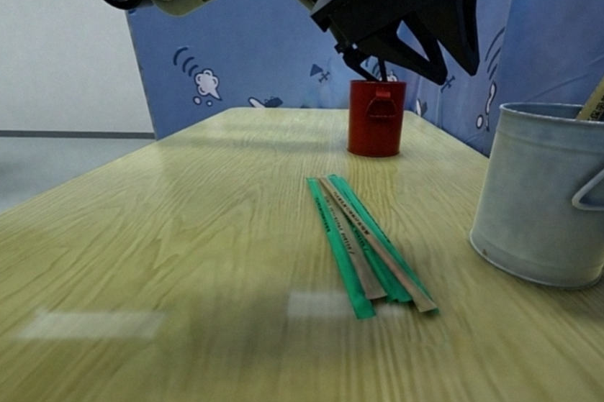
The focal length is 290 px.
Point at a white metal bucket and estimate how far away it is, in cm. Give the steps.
Position in the image: (578, 208)
Endpoints: (547, 286), (587, 120)
Size in pixels = √((587 − 547)² + (286 − 120)²) = 171 px
Real size ≈ 11.6 cm
Depth = focal length × real size / size in pixels = 290 × 11.6 / 171 = 19.7 cm
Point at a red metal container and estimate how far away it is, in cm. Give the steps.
Position in the image: (365, 116)
Endpoints: (375, 157), (378, 82)
Size in pixels = √((378 − 375)² + (157 − 82)²) = 75 px
Real size ≈ 11.5 cm
Depth = focal length × real size / size in pixels = 290 × 11.5 / 75 = 44.5 cm
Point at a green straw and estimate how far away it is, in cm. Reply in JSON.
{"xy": [361, 240], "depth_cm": 24.9}
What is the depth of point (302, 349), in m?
0.159
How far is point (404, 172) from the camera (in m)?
0.427
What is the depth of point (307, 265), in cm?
22.6
